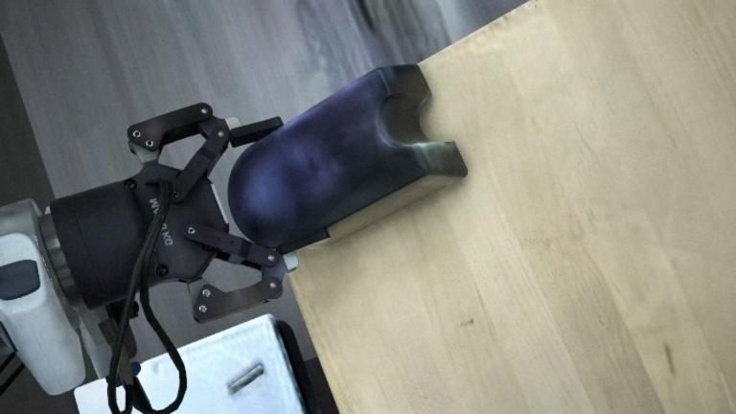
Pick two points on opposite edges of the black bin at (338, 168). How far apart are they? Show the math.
Actual size ≈ 15.8 cm
Opposite edges: (232, 218), (419, 123)
Apparent size = √((419 − 232)² + (218 − 123)²) = 210 px
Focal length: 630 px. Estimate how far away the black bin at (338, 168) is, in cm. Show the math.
Depth = focal length × actual size / apparent size = 630 × 15.8 / 210 = 47.4 cm
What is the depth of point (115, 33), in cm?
174.6
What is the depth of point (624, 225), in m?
0.421
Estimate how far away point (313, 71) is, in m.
1.488
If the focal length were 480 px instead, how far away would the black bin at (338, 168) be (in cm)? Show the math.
Depth = focal length × actual size / apparent size = 480 × 15.8 / 210 = 36.1 cm
